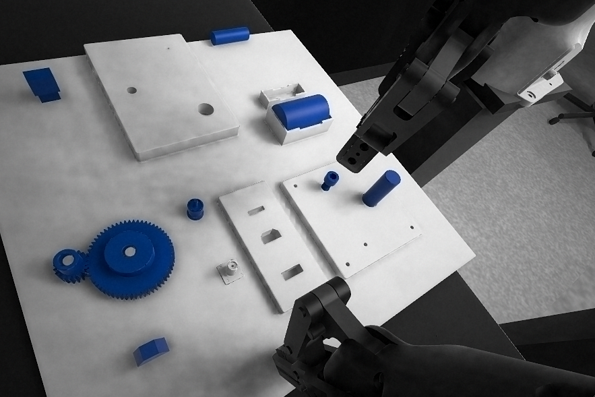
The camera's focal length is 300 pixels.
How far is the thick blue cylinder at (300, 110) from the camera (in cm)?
30.0
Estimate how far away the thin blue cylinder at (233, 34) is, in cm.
38.2
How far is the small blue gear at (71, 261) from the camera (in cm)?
22.5
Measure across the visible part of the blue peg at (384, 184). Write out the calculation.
True size ≈ 4.4 cm
Edge pixels: (365, 204), (396, 173)
Apparent size = √((396 − 365)² + (204 − 173)²) = 44 px
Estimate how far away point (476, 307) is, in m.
0.29
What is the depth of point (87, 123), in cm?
28.0
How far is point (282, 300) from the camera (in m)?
0.24
